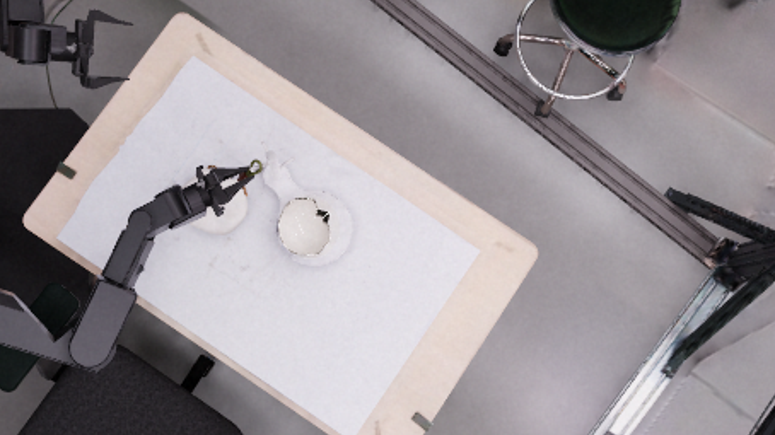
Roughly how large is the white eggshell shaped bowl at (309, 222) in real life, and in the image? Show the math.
Actual span ≈ 13.7 cm
Edges: (308, 194), (308, 259)
Span in the image = 259 − 194 = 65 px
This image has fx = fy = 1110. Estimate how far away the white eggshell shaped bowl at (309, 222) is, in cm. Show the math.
Depth = focal length × actual span ÷ span in the image = 1110 × 13.7 ÷ 65 = 234.0 cm
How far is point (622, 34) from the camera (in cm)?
269.9
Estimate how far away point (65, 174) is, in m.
2.473
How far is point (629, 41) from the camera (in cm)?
269.9
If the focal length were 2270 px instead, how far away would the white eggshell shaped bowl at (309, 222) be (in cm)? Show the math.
Depth = focal length × actual span ÷ span in the image = 2270 × 13.7 ÷ 65 = 478.4 cm
